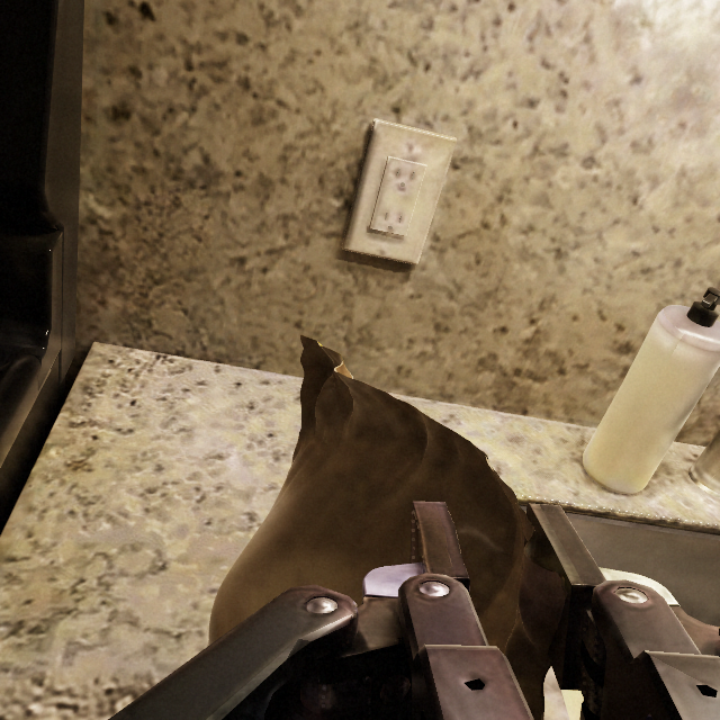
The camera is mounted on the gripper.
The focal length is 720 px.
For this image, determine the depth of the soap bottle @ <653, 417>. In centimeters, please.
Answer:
approximately 63.6 cm
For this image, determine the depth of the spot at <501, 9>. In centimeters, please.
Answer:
approximately 53.8 cm
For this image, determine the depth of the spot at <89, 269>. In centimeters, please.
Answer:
approximately 64.5 cm
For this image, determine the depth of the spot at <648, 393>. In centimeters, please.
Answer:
approximately 62.9 cm
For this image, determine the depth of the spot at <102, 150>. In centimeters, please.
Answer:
approximately 58.5 cm
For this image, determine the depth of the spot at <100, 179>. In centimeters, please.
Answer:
approximately 59.9 cm
